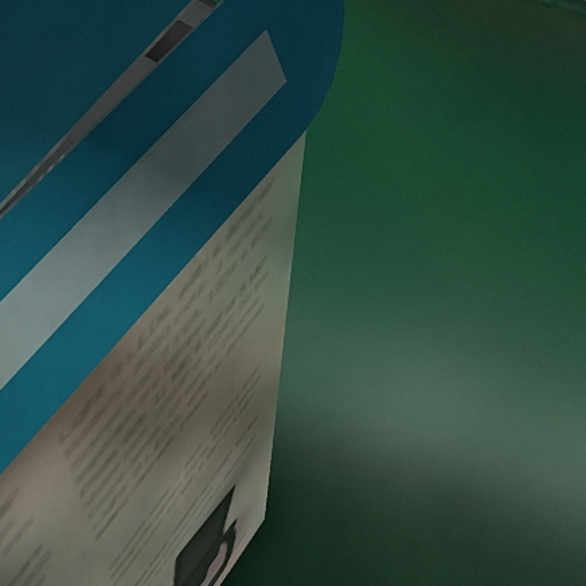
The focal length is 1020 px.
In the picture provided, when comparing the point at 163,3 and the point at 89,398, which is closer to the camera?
the point at 163,3

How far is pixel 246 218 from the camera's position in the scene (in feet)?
0.577

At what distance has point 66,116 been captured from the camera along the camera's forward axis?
11.9 centimetres

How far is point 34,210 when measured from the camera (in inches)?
4.52

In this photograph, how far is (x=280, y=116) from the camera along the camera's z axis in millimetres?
143

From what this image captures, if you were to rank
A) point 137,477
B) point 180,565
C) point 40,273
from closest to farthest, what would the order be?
point 40,273 < point 137,477 < point 180,565

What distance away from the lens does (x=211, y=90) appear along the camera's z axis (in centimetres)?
13.1

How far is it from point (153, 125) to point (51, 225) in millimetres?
18

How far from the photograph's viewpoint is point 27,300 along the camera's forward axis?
0.383 feet

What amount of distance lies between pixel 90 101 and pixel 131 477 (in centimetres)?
9.3

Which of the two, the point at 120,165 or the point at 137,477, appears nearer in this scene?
the point at 120,165

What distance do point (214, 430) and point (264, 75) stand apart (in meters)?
0.113

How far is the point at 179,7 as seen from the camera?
5.01 inches

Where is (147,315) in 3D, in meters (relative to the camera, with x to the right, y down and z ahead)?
(-0.022, 0.003, 0.157)

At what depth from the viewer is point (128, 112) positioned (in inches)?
4.80

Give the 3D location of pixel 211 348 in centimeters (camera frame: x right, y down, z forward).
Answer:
(-1.6, 1.1, 19.7)

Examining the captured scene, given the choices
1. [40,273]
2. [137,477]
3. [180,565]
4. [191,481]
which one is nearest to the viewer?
[40,273]

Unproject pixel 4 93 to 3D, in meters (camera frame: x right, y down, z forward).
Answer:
(-0.034, -0.024, 0.123)

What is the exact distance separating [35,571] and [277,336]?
8.7 centimetres

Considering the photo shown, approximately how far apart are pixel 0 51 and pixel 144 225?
27mm

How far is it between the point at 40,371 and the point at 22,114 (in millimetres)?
30

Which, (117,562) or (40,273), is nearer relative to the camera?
(40,273)

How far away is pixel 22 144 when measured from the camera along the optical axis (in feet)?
0.385
